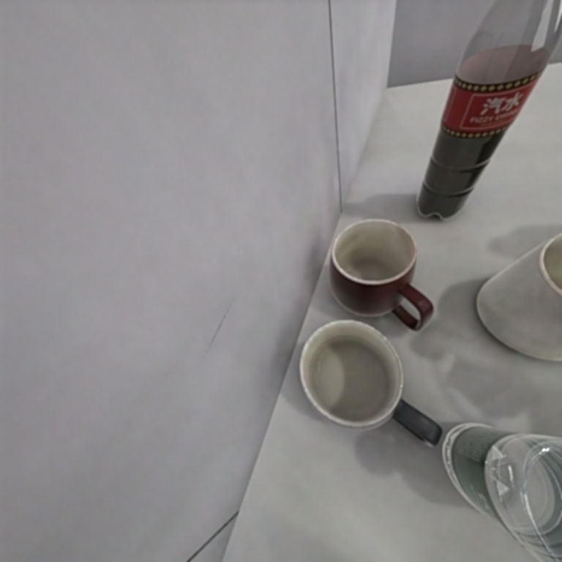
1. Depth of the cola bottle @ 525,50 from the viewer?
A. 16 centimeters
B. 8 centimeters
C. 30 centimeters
A. 16 centimeters
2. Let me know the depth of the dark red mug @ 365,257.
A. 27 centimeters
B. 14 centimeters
A. 27 centimeters
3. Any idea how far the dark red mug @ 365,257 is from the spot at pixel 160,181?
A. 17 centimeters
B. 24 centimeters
B. 24 centimeters
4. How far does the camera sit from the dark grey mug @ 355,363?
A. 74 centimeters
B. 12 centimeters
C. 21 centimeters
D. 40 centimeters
C. 21 centimeters
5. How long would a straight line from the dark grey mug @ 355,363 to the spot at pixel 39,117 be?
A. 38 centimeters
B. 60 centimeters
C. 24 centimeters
C. 24 centimeters
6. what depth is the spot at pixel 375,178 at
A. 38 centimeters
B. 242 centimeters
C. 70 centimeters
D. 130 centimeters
A. 38 centimeters
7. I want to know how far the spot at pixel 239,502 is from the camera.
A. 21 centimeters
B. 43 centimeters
A. 21 centimeters
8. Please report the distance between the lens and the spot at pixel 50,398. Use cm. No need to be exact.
6 centimeters
